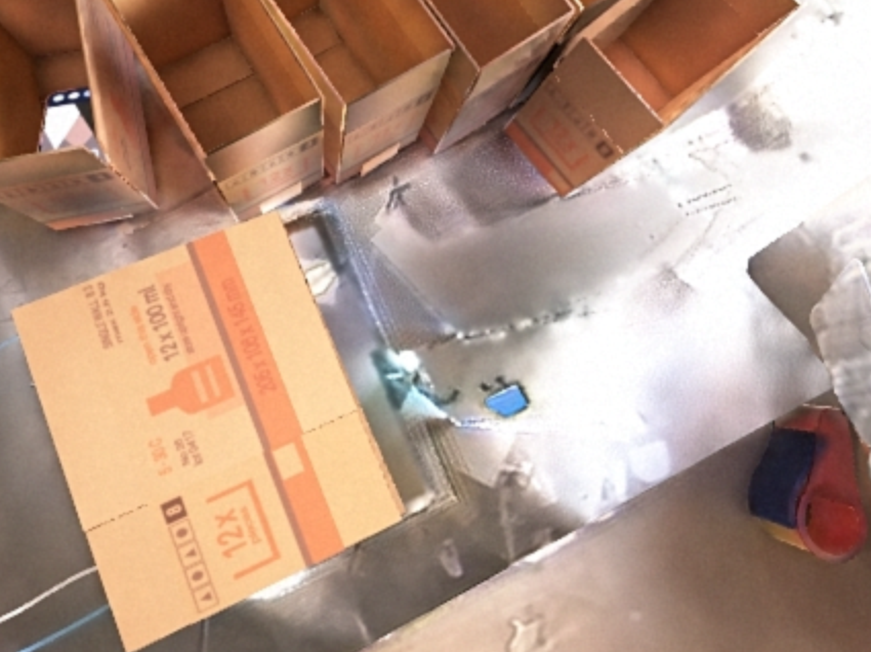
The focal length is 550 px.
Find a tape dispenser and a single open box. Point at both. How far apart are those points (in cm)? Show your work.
Tape dispenser: at (833, 521), depth ~ 64.5 cm
Single open box: at (599, 72), depth ~ 49.8 cm
Difference across the image ~ 57.8 cm
Depth difference = 64.5 - 49.8 = 14.7 cm
Straight-line distance = sqrt(difference across the image**2 + depth difference**2) = sqrt(57.8**2 + 14.7**2) = 59.6 cm
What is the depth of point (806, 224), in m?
0.63
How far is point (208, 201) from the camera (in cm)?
63.3
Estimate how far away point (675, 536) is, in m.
0.65
